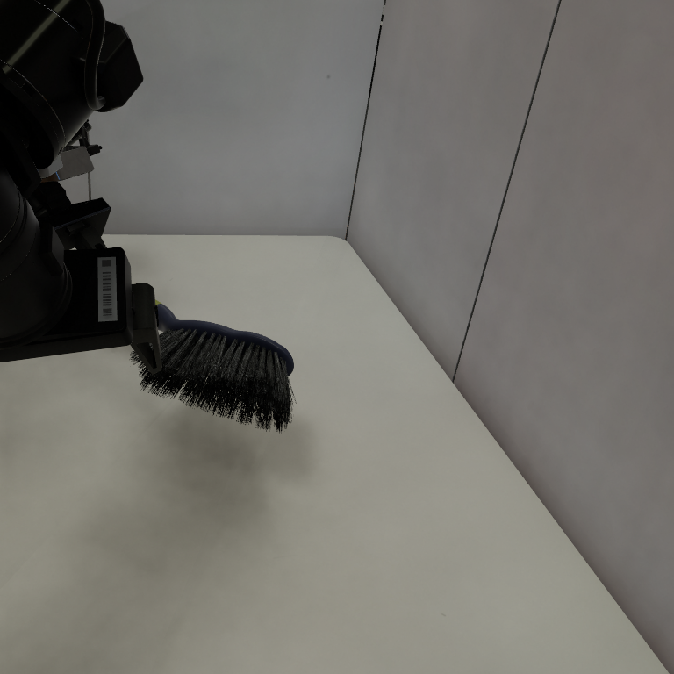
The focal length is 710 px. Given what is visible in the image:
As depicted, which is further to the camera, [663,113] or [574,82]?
[574,82]

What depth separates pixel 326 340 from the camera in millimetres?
873

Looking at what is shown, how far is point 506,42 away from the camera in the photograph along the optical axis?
712mm

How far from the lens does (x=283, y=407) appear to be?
0.570 metres

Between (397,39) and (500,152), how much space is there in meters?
0.312

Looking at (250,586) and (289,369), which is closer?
(250,586)

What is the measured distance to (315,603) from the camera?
0.543 meters

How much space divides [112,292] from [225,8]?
2.329ft

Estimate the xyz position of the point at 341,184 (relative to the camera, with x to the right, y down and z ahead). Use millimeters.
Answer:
(8, -239, 1107)

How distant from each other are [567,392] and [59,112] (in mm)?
508

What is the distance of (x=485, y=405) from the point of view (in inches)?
30.77

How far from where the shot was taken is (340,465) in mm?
681

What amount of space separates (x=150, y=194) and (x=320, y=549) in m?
0.643

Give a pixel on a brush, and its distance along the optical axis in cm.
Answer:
[248,367], 57.2 cm

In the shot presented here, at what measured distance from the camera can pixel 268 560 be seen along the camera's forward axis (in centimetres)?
57.1

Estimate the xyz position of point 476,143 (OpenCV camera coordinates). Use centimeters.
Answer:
(15.3, -21.3, 77.5)

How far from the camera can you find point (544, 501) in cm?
68.8

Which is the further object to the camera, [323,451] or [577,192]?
[323,451]
